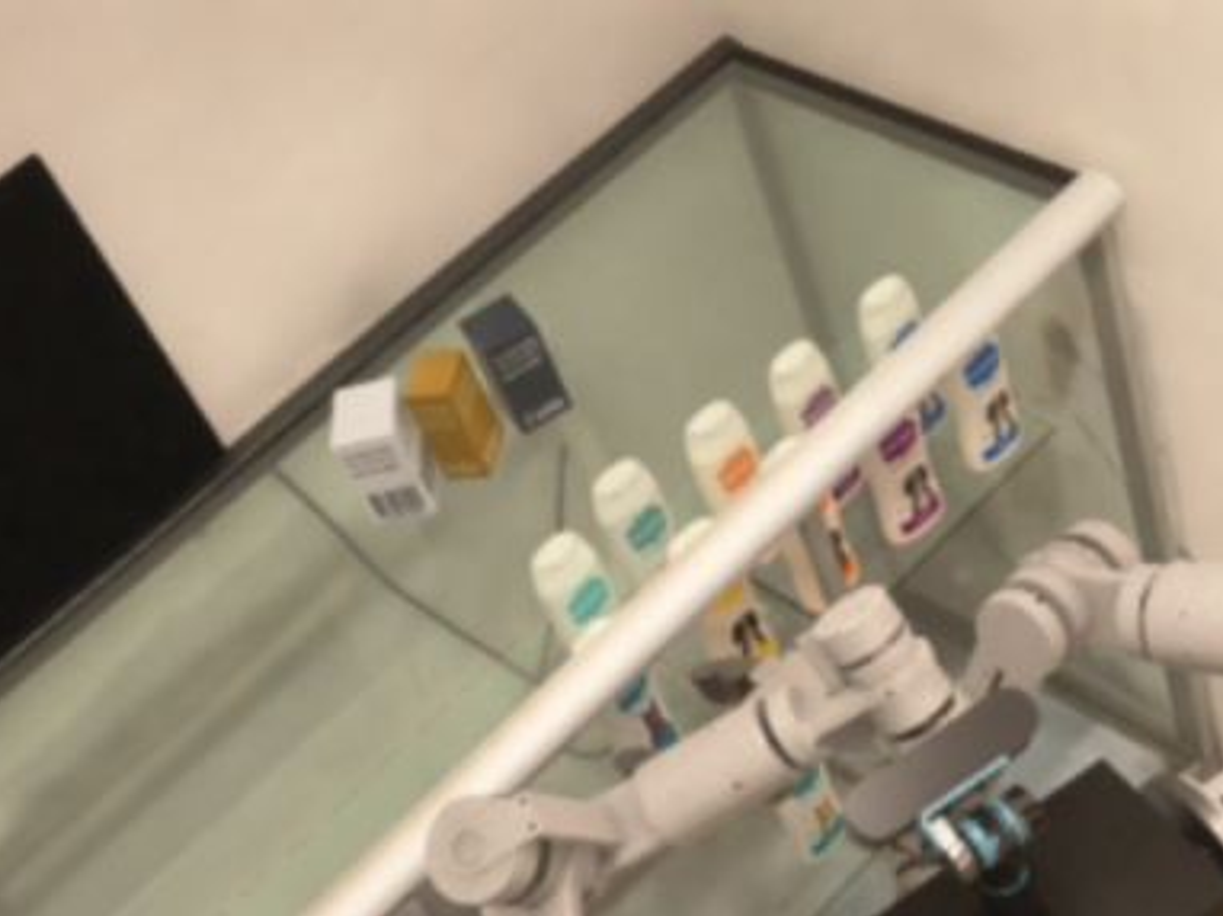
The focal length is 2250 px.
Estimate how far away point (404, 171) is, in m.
2.28
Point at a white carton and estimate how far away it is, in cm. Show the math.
Position in the image: (401, 459)
Endpoints: (351, 388), (415, 521)
Size in pixels = √((415 − 351)² + (521 − 388)²) = 148 px
Real size ≈ 13.7 cm
Depth = focal length × real size / size in pixels = 2250 × 13.7 / 148 = 208.3 cm
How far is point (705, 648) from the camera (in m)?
2.24
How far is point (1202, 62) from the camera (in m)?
2.03
